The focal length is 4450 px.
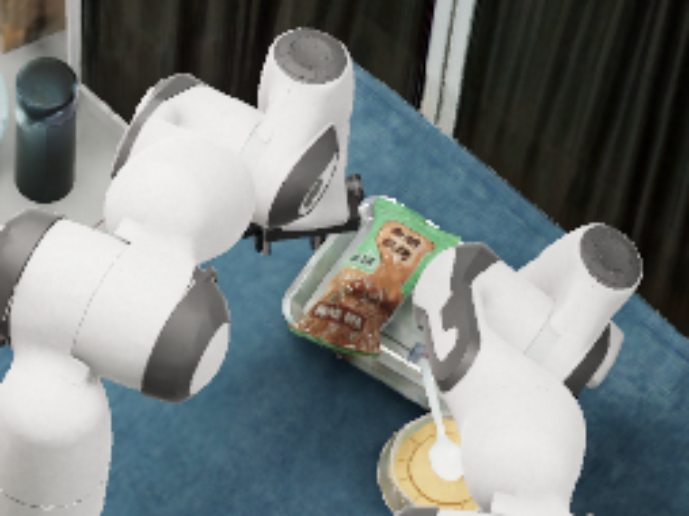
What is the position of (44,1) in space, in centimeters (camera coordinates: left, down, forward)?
(36.6, -31.3, 545.7)

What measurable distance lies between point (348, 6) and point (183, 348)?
1115 millimetres

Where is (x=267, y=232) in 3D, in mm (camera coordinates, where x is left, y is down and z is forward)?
(73, -24, 4189)

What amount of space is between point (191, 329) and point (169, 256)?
0.261 ft

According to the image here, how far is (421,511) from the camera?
12.621 feet

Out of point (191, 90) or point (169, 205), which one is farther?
point (191, 90)

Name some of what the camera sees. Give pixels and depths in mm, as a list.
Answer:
- white spoon [446, 452]: 4397 mm
- dark flask [47, 169]: 5338 mm

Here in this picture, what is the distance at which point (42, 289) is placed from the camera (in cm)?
370.6

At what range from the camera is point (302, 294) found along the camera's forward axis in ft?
14.817

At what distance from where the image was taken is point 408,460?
439.5cm

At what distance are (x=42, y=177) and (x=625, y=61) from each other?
1.089m

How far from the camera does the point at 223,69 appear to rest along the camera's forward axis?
16.546 ft

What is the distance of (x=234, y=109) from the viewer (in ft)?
13.386

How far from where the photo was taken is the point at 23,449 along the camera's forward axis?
12.206 feet

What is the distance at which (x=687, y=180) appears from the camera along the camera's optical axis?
4562 mm

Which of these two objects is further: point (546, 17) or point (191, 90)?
point (546, 17)

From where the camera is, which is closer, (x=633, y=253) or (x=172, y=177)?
(x=172, y=177)

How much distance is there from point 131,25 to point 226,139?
1.110 m
